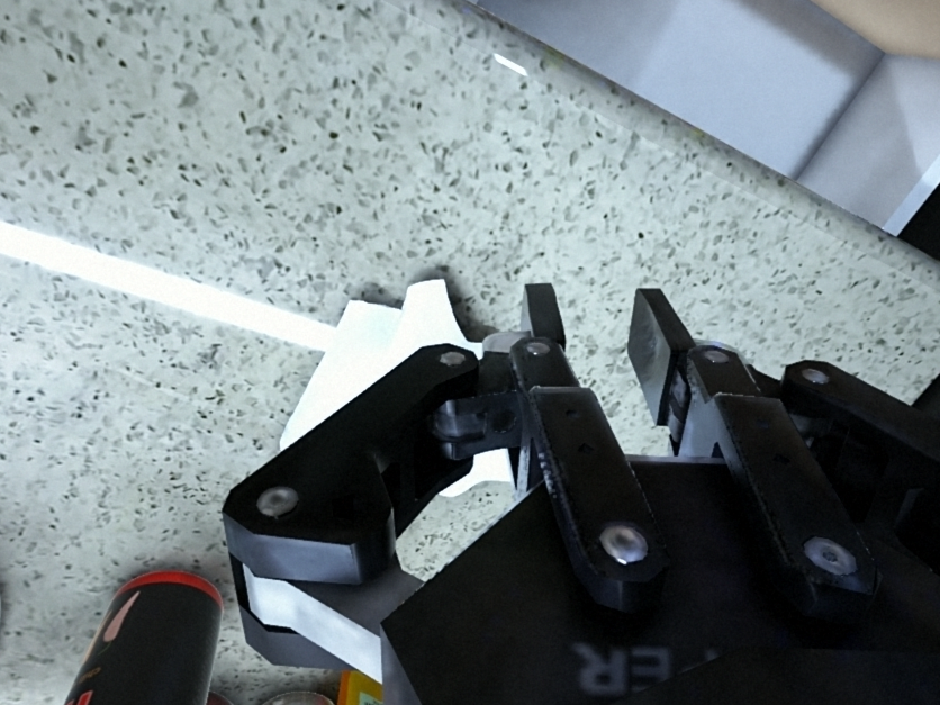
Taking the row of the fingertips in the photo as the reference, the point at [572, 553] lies below it.
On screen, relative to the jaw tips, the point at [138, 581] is lower.
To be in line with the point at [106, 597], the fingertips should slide 20.7 cm left.
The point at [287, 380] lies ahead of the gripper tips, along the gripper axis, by 4.9 cm.
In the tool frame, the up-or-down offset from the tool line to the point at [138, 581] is 15.1 cm down.
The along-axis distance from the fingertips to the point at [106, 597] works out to 3.5 cm.
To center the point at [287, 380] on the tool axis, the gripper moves 11.1 cm left and 5.4 cm down.
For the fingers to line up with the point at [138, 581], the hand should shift 18.6 cm left.
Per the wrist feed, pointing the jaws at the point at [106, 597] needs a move down.
